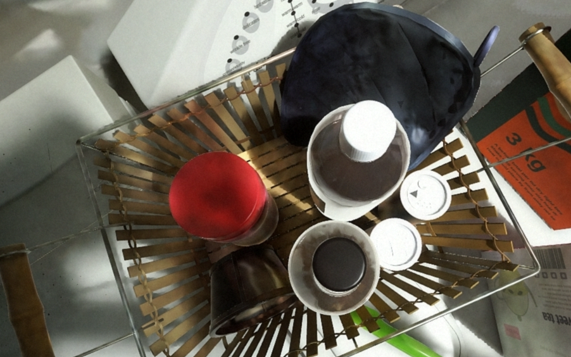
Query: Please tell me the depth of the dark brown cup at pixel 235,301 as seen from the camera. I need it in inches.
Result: Maybe 10.0 inches.
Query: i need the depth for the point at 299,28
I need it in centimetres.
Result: 35.3 centimetres or so.
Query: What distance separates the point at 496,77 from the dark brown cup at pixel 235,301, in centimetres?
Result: ~40.5 centimetres
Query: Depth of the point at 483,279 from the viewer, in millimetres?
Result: About 333 millimetres from the camera.
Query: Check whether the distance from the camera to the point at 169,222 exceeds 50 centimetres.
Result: no
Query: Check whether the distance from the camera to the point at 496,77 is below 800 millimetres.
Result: yes
